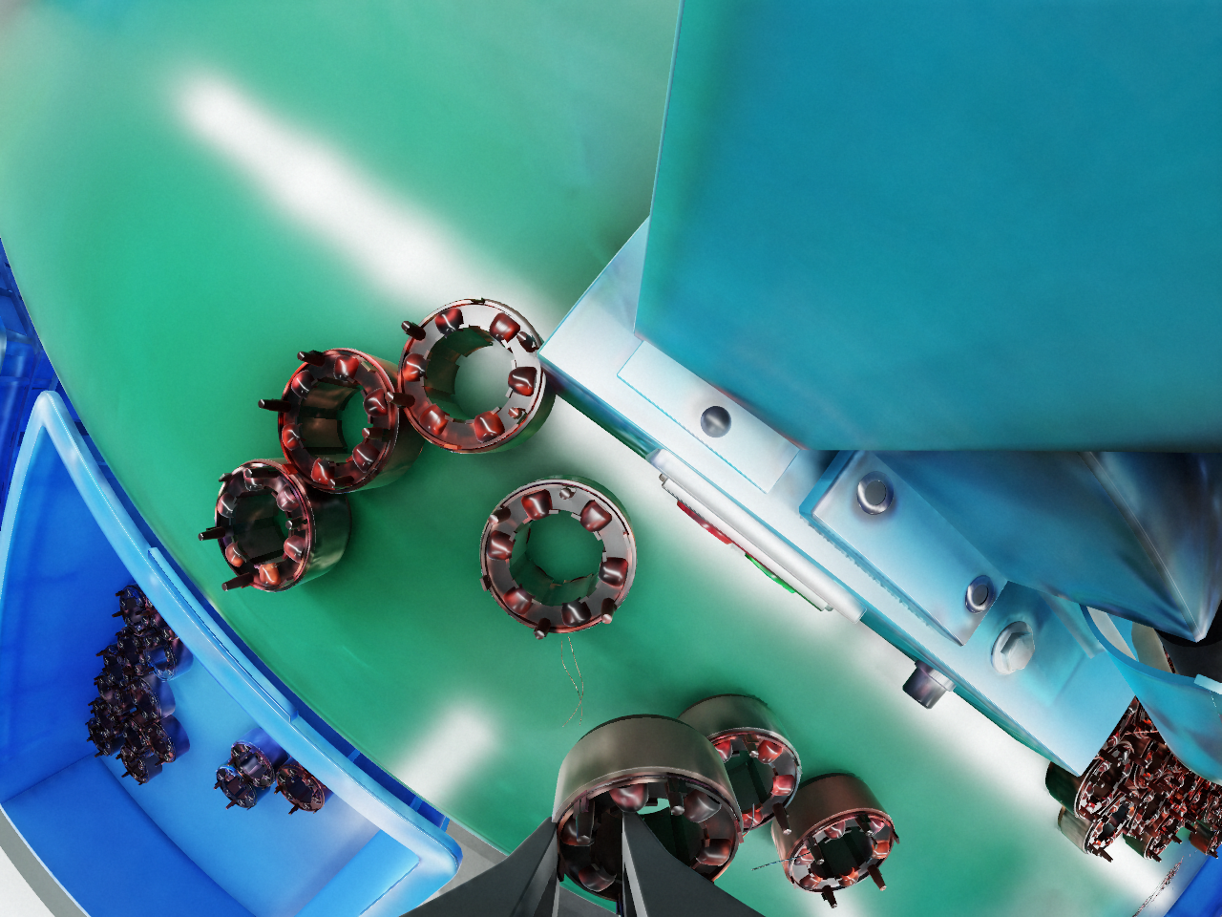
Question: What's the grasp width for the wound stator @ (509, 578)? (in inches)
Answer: About 1.9 inches.

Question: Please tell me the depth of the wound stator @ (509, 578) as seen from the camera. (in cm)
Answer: About 16.0 centimeters.

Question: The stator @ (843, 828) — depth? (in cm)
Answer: About 15.6 centimeters.

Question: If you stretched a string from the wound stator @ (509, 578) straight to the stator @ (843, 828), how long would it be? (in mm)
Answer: About 161 millimeters.

